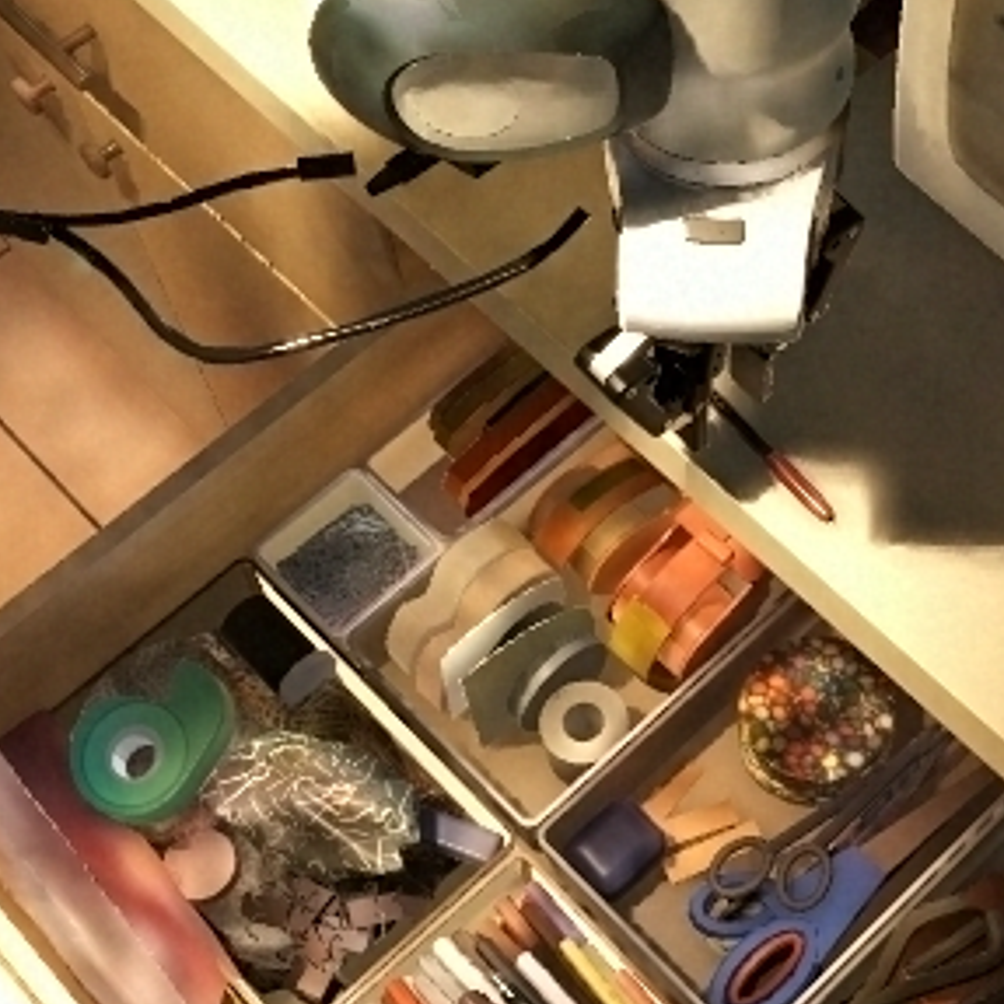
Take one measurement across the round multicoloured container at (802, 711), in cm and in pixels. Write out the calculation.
Physical span ≈ 8.0 cm
Edge pixels: (739, 722), (894, 722)
Apparent span = 894 - 739 = 155 px
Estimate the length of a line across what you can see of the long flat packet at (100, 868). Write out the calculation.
Physical span ≈ 6.7 cm
Edge pixels: (33, 919), (142, 837)
Apparent span = sqrt((142 - 33)^2 + (919 - 837)^2) = 136 px
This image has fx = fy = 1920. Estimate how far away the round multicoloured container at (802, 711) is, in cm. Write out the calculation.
Depth = focal length * physical span / apparent span = 1920 * 8.0 / 155 = 99.1 cm
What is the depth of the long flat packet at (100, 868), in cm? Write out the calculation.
Depth = focal length * physical span / apparent span = 1920 * 6.7 / 136 = 94.6 cm
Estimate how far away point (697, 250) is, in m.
0.652
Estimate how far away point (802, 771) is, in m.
0.972
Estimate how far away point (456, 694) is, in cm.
100.6
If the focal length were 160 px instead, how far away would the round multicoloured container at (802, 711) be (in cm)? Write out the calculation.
Depth = focal length * physical span / apparent span = 160 * 8.0 / 155 = 8.3 cm
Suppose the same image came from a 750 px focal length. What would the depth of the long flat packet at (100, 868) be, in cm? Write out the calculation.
Depth = focal length * physical span / apparent span = 750 * 6.7 / 136 = 36.9 cm
